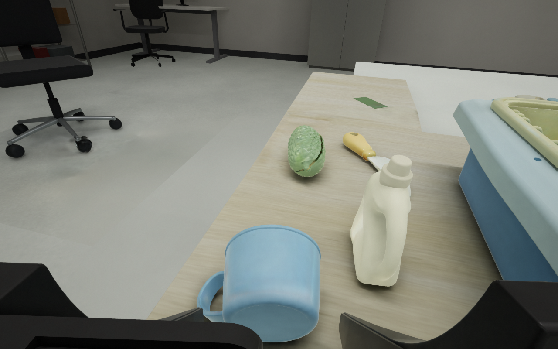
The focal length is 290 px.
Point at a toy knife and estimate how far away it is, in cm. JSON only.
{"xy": [358, 143], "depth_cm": 36.1}
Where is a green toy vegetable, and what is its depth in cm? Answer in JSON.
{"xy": [311, 156], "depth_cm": 29.2}
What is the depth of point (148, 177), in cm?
167.3
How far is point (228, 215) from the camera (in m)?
0.26
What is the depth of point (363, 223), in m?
0.20
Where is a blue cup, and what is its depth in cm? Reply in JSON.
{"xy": [262, 289], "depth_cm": 13.6}
